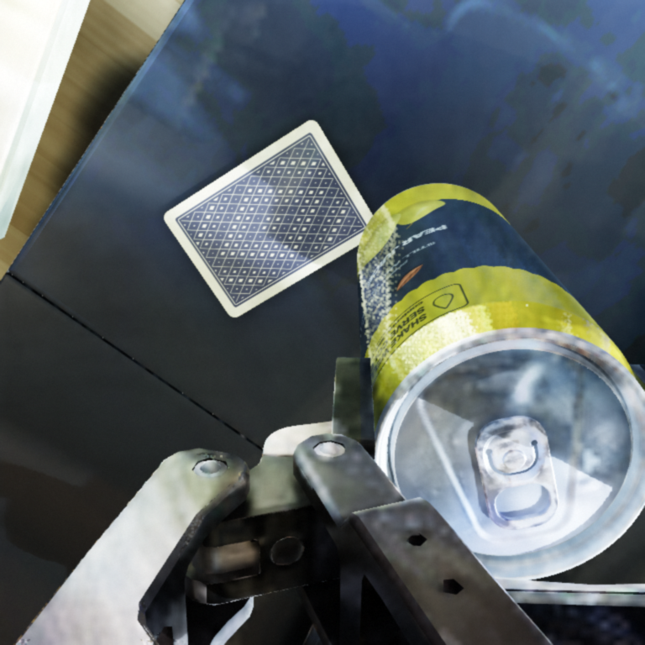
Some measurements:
In this image, the depth of the playing card at [285, 195] is roughly 0.37 m.
In camera coordinates, the spot at pixel [14, 617] has a depth of 0.46 m.
The spot at pixel [135, 392] sits 0.41 m from the camera.
Of the spot at pixel [569, 244] and the spot at pixel [411, 593], the one farther from the camera is the spot at pixel [569, 244].
The distance between the camera and the spot at pixel [390, 414] comes out to 0.14 m.
